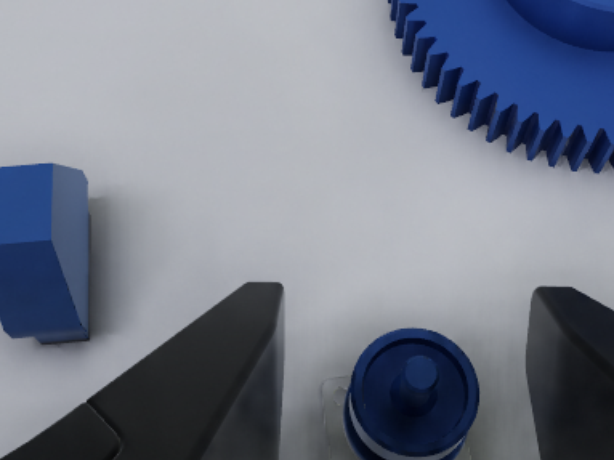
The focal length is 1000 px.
Checking: how far is the blue block located at x=29, y=213 from my camera right now?
Answer:
0.113 m
How far does the spot at pixel x=371, y=241 sit from the blue block located at x=29, y=213?
Answer:
0.048 m
Depth-wise, the spot at pixel x=491, y=74 or the spot at pixel x=276, y=452: which comes first?
Answer:
the spot at pixel x=276, y=452
